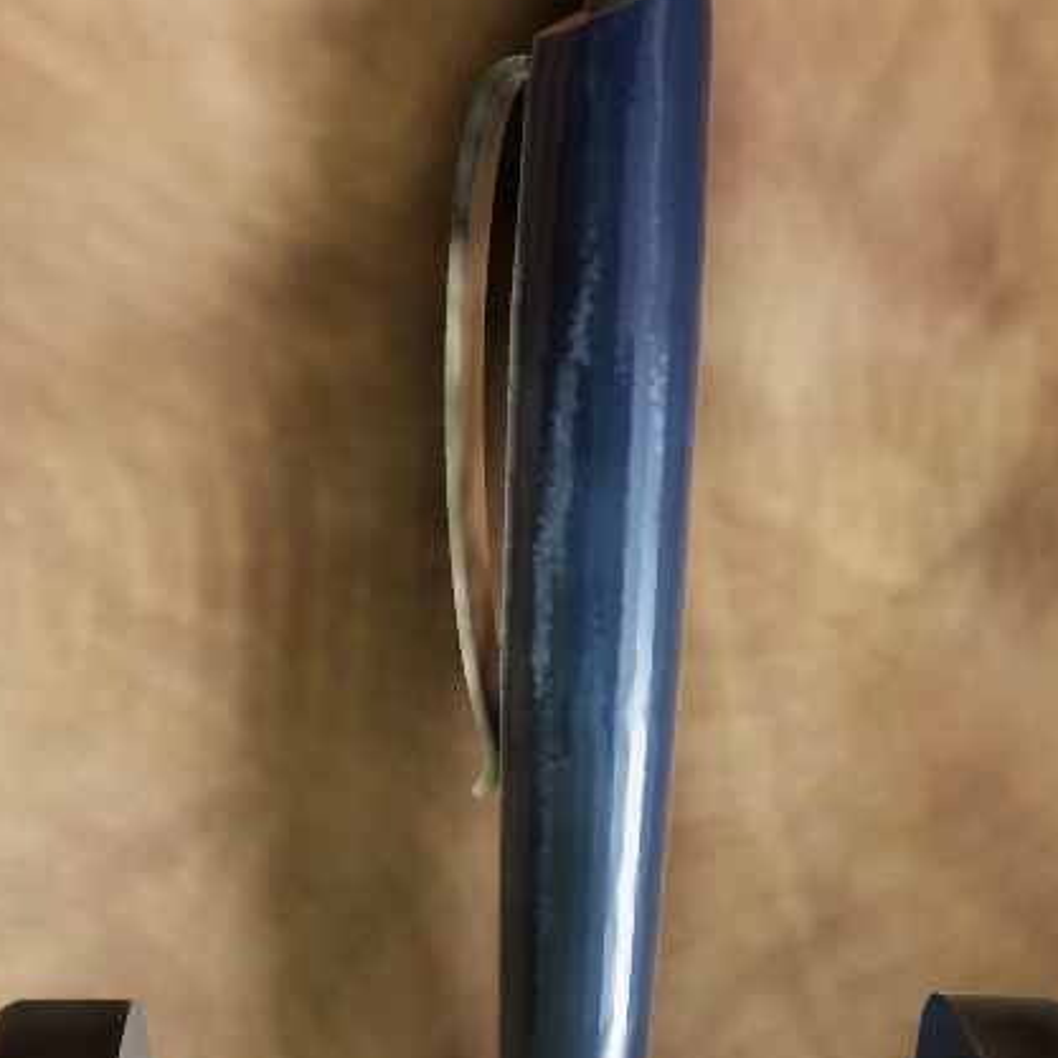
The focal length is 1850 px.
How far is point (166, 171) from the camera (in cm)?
11.6
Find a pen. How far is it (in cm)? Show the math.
Location: (620, 617)
Endpoints: (454, 603), (684, 613)
Size in the image = √((684 − 454)² + (613 − 603)²) = 230 px
Physical size ≈ 1.5 cm
Depth = focal length × physical size ÷ size in the image = 1850 × 1.5 ÷ 230 = 12.1 cm
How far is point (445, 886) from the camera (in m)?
0.139
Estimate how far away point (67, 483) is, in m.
0.125
